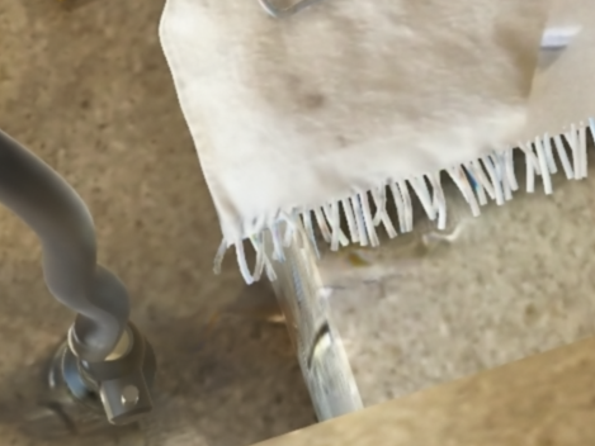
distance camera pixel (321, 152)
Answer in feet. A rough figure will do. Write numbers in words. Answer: Five feet.
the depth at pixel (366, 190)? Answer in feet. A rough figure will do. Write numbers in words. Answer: Five feet.
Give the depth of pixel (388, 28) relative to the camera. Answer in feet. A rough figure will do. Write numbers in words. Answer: Five feet.
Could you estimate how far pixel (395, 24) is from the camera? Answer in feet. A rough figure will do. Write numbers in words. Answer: Five feet.
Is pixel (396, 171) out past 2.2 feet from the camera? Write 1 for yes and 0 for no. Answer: 1
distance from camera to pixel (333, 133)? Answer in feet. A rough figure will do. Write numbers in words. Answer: Five feet.
